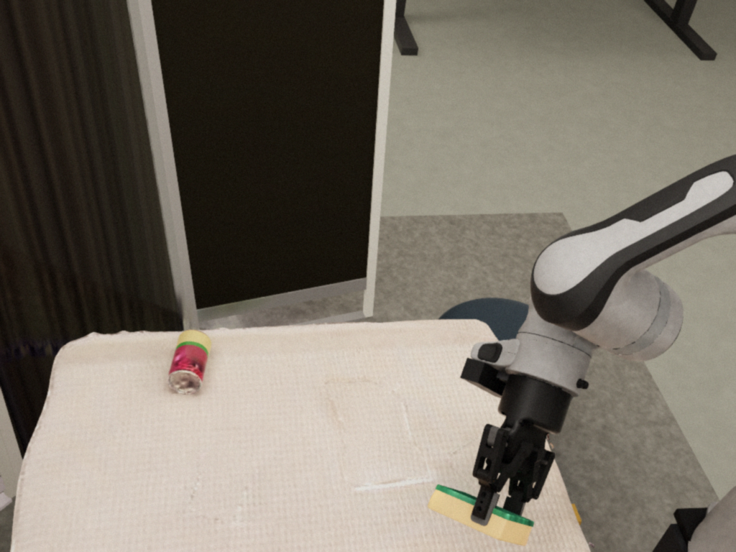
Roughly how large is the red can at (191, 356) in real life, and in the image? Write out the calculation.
Actual span ≈ 10.2 cm
Endpoints: (181, 393), (199, 329)
Apparent span = sqrt((199 - 181)^2 + (393 - 329)^2) = 66 px
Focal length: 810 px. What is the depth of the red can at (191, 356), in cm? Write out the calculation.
Distance = focal length * actual span / apparent span = 810 * 10.2 / 66 = 125.2 cm
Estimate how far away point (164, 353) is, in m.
1.279
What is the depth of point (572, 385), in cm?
90.1
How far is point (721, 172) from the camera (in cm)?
74.3
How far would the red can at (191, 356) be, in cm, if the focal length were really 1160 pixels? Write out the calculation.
Distance = focal length * actual span / apparent span = 1160 * 10.2 / 66 = 179.3 cm
